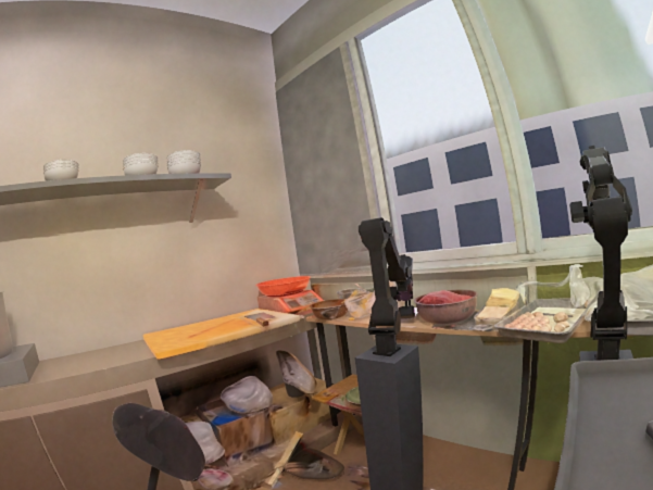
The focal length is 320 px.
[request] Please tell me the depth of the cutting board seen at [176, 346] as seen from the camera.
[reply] approx. 109.6 cm
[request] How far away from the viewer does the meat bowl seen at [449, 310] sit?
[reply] approx. 103.3 cm
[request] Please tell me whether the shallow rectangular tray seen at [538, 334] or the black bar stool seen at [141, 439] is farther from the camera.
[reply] the shallow rectangular tray
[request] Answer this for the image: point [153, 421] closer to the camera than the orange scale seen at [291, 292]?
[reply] yep
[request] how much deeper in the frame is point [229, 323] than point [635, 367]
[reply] approx. 108.1 cm
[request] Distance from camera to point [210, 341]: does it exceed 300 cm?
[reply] nope
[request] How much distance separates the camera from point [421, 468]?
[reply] approx. 90.8 cm
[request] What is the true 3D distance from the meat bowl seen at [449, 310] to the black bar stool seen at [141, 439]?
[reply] approx. 97.8 cm
